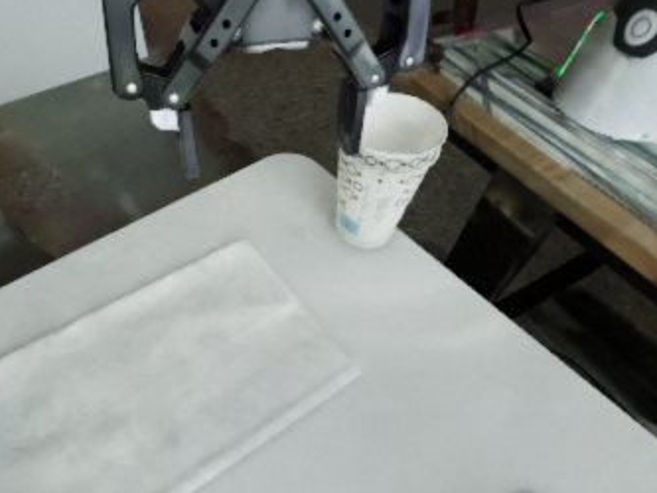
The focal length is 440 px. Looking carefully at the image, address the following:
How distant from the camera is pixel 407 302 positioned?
1.407 feet

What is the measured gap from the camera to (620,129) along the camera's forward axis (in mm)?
579

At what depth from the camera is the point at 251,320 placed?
391 millimetres

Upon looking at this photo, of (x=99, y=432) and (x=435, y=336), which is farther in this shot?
(x=435, y=336)

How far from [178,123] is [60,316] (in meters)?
0.266

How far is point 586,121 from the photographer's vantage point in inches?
23.27

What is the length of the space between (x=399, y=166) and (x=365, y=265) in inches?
4.64

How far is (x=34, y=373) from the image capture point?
1.084 feet

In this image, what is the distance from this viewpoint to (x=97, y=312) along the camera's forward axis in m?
0.371

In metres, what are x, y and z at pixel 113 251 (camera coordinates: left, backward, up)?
(0.221, -0.422, -0.006)

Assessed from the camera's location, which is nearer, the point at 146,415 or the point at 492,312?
the point at 146,415

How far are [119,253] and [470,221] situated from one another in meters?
0.549

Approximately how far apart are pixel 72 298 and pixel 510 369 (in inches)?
15.73

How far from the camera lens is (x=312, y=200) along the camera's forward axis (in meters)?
0.502

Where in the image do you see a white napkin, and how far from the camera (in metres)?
(62,456), 0.295 metres

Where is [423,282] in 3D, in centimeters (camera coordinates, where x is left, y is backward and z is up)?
(-8.9, -44.6, -3.8)

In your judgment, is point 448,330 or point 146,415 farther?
point 448,330

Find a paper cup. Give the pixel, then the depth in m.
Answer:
(381,210), 0.414 m

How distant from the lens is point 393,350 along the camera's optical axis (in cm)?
39.4
